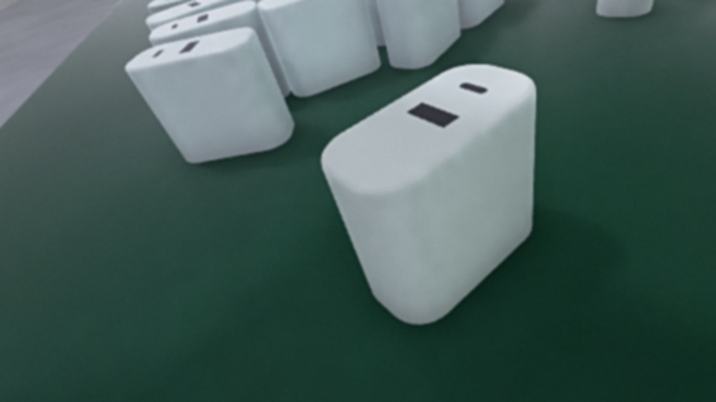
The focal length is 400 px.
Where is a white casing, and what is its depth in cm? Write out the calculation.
Pixel: (214, 89)
Endpoints: (159, 120), (272, 72)
Size in pixels = sqrt((272 - 159)**2 + (120 - 72)**2) = 123 px
Actual size ~ 4.6 cm
Distance from the camera = focal length * actual size / size in pixels = 400 * 4.6 / 123 = 15.0 cm
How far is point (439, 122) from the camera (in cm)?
7.8
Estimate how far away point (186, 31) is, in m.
0.167
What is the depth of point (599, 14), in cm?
20.2
